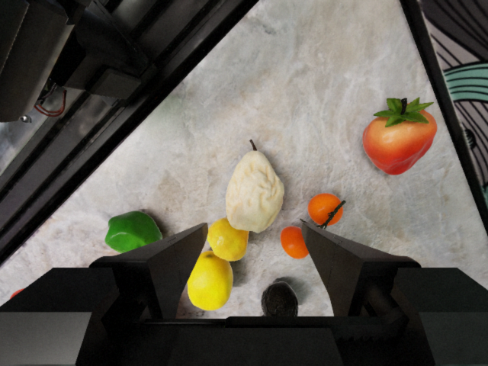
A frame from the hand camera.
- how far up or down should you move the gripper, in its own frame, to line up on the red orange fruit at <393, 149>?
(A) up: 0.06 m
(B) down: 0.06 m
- A
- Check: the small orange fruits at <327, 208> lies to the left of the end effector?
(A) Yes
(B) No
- B
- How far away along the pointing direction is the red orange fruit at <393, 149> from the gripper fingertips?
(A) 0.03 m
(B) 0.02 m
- A
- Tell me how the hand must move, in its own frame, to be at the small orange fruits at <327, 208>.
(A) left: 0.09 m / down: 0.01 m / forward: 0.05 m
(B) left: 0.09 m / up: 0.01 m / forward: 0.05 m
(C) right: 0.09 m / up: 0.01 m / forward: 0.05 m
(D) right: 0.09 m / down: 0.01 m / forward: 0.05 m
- D
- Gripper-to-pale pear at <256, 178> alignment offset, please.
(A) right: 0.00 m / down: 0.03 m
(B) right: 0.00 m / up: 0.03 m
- B
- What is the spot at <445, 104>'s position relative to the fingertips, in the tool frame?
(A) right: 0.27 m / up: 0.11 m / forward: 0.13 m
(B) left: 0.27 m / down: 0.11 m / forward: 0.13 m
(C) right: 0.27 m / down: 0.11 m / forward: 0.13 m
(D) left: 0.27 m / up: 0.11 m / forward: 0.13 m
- A
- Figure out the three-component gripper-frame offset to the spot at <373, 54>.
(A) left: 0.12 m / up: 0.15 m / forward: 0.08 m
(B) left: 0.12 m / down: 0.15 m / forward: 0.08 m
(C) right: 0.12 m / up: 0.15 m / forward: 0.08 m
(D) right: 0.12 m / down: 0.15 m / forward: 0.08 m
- C
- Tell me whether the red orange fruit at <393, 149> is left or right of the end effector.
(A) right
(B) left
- A
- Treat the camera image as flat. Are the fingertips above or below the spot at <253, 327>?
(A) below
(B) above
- B
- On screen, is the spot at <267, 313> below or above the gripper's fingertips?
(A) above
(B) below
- B
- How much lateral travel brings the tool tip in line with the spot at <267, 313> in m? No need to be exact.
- Right: 0.02 m
